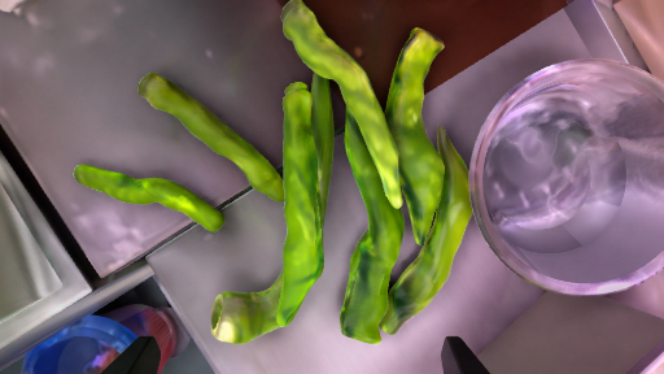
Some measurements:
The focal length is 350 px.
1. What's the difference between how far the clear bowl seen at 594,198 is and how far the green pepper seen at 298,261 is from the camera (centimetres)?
5.3
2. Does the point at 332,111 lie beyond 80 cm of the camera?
no
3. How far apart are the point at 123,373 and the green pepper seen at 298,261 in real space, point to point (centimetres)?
20.3
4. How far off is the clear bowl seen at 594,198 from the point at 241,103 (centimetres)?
35.9
